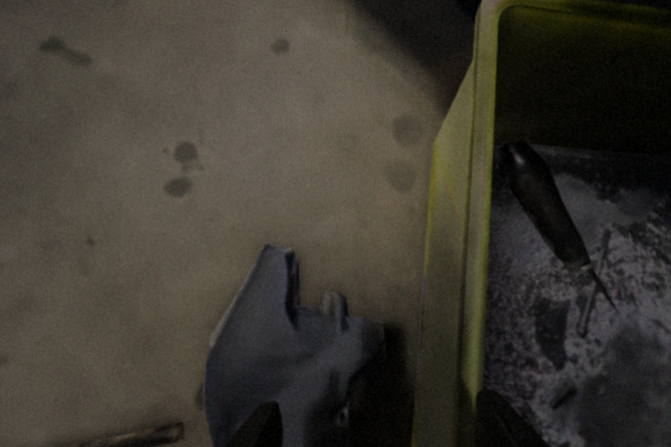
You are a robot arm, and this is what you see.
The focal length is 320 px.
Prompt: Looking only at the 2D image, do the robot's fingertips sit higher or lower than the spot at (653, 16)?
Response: The robot's fingertips are lower in the 2D image.

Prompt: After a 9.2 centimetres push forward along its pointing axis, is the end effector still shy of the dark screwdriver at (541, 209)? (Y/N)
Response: Y

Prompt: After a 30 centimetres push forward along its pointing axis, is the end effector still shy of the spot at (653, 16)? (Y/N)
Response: N

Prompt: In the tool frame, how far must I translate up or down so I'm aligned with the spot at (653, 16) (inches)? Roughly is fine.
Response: In gripper coordinates, the vertical correction needed to align with the spot at (653, 16) is 5 inches up.

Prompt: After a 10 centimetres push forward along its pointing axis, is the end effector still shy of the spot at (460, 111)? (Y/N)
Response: Y

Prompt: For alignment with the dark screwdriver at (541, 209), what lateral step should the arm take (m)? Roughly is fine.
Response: For the dark screwdriver at (541, 209): 0.16 metres to the right.

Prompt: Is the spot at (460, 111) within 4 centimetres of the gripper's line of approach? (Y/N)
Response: N

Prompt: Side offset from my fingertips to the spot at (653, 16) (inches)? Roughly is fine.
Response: Best guess: 6 inches to the right.

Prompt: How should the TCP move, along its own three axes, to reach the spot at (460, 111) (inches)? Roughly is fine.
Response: The hand-frame displacement from the fingertips to the spot at (460, 111) is 2 inches to the right, 3 inches up and 6 inches forward.

